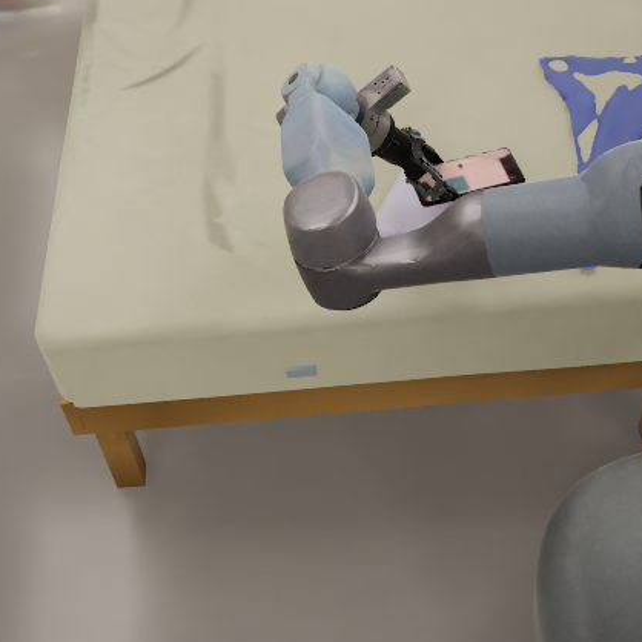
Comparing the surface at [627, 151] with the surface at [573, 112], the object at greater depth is the surface at [573, 112].
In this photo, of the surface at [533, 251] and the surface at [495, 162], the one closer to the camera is the surface at [533, 251].
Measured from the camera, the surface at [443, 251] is one hundred centimetres away.
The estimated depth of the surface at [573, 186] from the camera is ninety-six centimetres.
